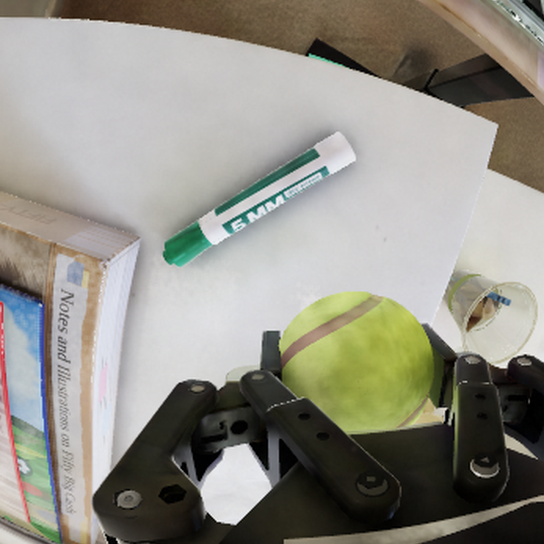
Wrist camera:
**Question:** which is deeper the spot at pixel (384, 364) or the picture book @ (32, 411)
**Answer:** picture book @ (32, 411)

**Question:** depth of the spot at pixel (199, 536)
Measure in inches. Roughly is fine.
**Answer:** 3

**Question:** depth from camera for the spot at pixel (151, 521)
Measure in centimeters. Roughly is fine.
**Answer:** 6

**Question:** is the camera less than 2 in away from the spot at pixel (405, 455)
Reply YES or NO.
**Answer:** NO.

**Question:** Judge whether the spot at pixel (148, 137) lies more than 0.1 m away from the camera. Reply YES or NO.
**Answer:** YES.

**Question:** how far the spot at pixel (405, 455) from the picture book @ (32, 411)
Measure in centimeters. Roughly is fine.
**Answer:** 22

